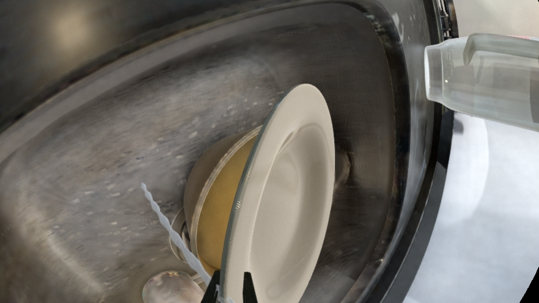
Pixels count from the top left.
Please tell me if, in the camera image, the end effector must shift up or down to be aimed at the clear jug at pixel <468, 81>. Up.
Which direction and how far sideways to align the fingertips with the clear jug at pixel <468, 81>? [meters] Right 0.320 m.
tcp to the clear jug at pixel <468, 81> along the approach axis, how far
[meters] 0.126 m.
